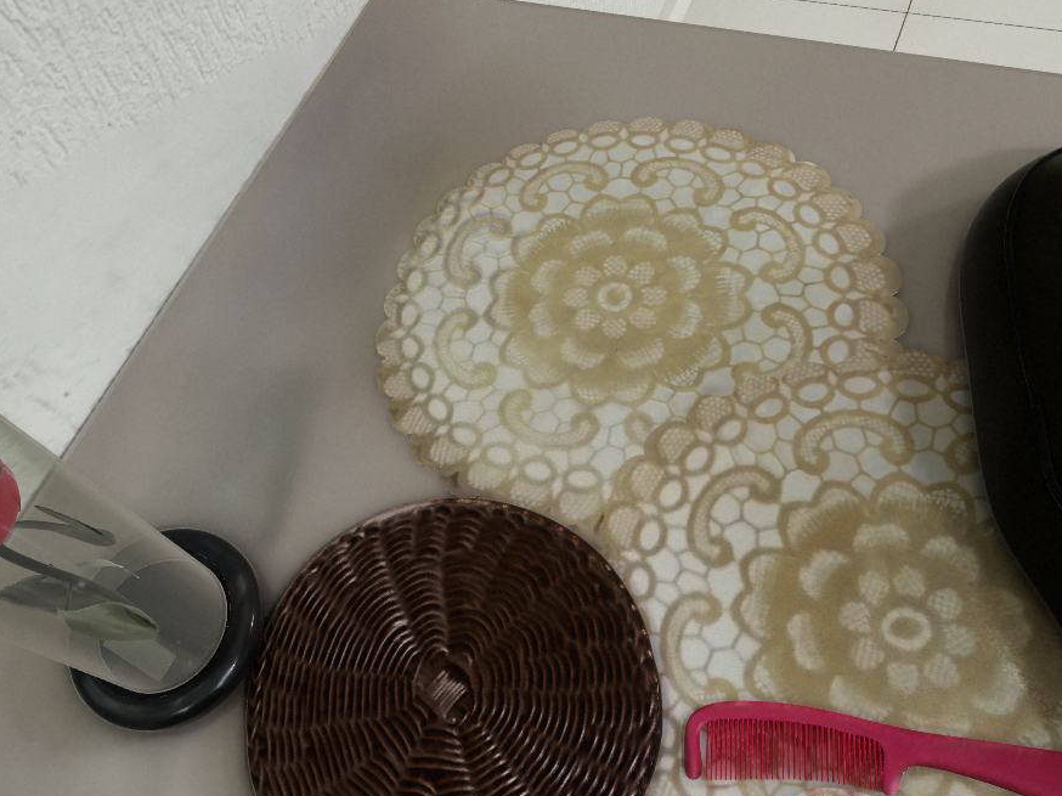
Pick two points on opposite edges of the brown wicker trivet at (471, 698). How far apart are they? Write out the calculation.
Real span ≈ 25.1 cm
Opposite edges: (247, 698), (662, 698)
Apparent span = 662 - 247 = 415 px
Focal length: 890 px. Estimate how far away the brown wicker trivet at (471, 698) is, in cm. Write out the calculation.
Distance = focal length · real span / apparent span = 890 · 25.1 / 415 = 53.8 cm
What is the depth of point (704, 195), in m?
0.667
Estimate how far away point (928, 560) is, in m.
0.515
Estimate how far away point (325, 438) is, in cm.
63.5
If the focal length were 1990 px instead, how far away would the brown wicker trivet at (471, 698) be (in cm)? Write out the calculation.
Distance = focal length · real span / apparent span = 1990 · 25.1 / 415 = 120.4 cm
